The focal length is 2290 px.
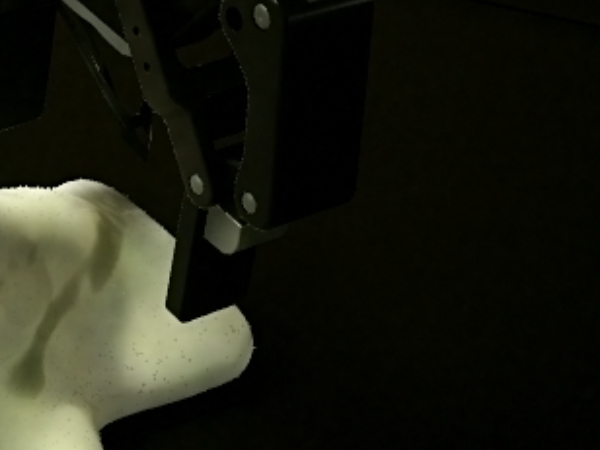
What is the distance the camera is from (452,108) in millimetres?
755

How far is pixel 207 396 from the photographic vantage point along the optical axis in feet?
2.043

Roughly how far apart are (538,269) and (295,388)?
100 millimetres

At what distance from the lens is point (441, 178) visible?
722 millimetres

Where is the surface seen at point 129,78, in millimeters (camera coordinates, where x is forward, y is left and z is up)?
(742, 55, 48)

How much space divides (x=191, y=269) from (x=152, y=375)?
5.8 centimetres

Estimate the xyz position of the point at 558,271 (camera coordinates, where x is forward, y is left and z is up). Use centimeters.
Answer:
(69.1, -7.7, -1.4)

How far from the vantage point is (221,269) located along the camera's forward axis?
22.27 inches

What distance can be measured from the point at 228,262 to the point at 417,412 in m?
0.092

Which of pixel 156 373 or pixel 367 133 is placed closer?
pixel 156 373

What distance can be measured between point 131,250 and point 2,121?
5.0 cm

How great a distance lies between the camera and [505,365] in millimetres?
652

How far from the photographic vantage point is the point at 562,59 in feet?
2.588

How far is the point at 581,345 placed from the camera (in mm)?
664

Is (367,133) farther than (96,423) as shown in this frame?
Yes

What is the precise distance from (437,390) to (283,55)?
6.56 inches

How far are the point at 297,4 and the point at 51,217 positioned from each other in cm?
12.4

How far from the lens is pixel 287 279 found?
26.34 inches

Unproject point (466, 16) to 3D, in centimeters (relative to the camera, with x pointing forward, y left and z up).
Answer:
(80.3, -5.8, 7.3)

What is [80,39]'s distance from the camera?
593 mm
